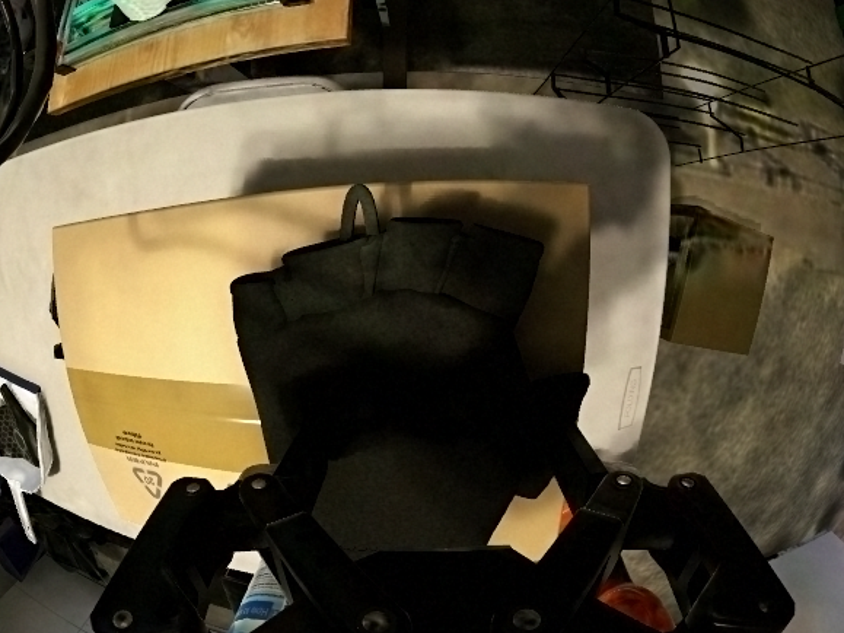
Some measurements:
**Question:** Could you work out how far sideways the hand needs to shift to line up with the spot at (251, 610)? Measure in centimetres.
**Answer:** My estimate is 18 centimetres to the left.

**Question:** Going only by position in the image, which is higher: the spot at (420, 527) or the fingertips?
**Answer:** In the image, the fingertips appear higher than the spot at (420, 527).

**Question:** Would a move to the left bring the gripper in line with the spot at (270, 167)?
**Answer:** Yes.

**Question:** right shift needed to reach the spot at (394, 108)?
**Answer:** No.

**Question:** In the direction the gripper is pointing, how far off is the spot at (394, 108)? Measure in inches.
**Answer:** Close to 9 inches.

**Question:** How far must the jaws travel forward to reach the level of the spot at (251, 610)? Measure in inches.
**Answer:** Approx. 3 inches.

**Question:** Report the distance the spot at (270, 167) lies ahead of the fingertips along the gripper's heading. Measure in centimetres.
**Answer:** Still 22 centimetres.

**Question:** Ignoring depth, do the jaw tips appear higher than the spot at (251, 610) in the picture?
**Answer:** Yes.

